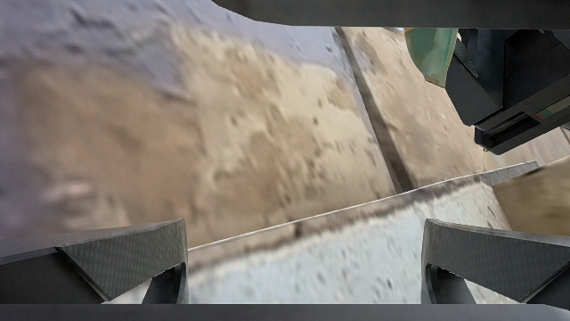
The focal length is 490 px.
What is the depth value of pixel (x=34, y=291)? (in cm) Digits only.
Answer: 5.2
pixel (x=514, y=160) or pixel (x=277, y=148) nearer to camera
Answer: pixel (x=277, y=148)
What depth would a depth sensor at the camera report for pixel (x=376, y=279)? (in cm) Digits only.
Answer: 34.7
What's the distance to pixel (x=77, y=131) from the camera position? (in cm) Digits only.
Answer: 24.6
